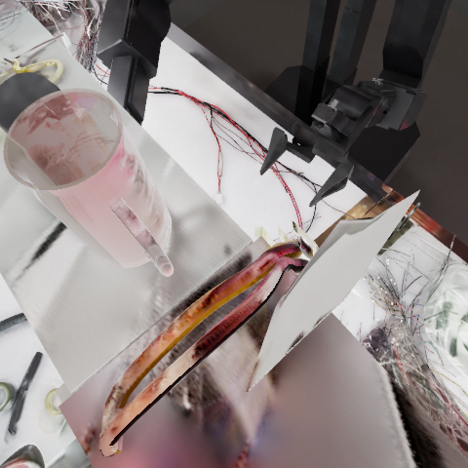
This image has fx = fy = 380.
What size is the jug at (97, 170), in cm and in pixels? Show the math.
Real size ≈ 17.4 cm
Edge pixels: (27, 106), (169, 237)
Size in the image = sqrt((169 - 27)^2 + (237 - 106)^2) = 193 px
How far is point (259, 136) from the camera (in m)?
0.885
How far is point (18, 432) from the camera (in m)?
0.697
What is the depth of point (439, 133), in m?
1.674
